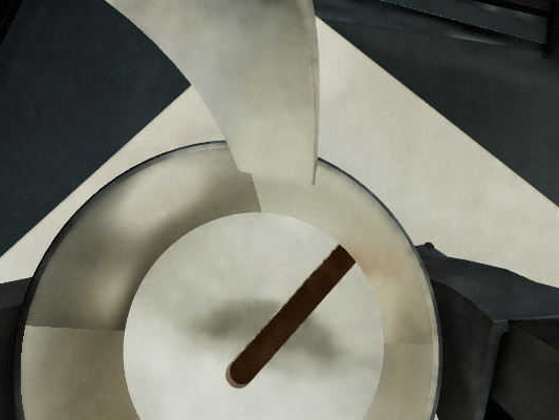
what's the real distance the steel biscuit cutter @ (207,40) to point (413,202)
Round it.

0.11 m.

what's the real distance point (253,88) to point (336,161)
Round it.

0.10 m.

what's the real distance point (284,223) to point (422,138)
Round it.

0.05 m.

